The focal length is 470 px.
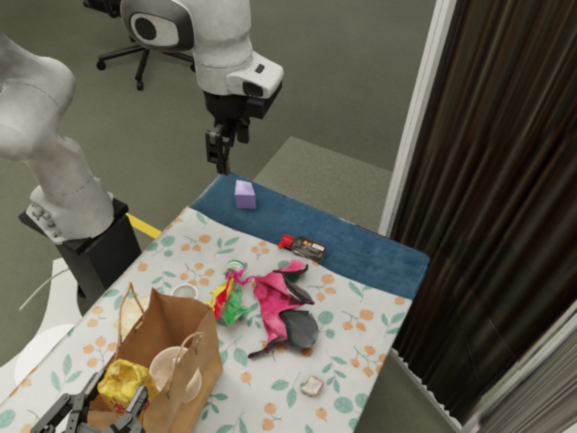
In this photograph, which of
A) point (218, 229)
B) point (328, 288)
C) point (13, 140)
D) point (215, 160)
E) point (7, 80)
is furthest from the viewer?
point (218, 229)

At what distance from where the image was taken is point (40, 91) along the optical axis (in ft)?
2.90

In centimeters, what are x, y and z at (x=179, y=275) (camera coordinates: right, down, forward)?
(-24.9, 13.5, 107.6)

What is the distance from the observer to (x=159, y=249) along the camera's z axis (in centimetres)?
112.6

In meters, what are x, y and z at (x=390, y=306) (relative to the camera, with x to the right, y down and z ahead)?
(0.224, 0.197, 1.030)

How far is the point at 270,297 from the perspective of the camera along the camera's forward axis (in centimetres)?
102.1

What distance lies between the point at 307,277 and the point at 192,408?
1.236 feet

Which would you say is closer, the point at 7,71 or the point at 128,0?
the point at 128,0

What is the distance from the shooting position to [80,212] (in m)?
1.08

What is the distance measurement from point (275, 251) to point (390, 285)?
0.916 ft

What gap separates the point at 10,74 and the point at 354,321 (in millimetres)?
832

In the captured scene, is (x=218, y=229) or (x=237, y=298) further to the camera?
(x=218, y=229)

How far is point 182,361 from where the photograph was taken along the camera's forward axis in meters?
0.69

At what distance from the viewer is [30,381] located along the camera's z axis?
91.0 centimetres

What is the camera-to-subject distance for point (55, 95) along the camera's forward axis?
90.9cm

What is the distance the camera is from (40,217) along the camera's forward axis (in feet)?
3.80

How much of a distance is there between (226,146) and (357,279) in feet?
1.56
